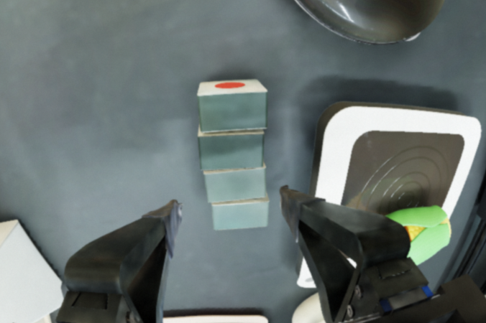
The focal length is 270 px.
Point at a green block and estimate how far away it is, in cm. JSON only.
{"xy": [236, 183], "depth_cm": 15.7}
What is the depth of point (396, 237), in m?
0.074
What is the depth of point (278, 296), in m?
0.284
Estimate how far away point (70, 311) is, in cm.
6.2
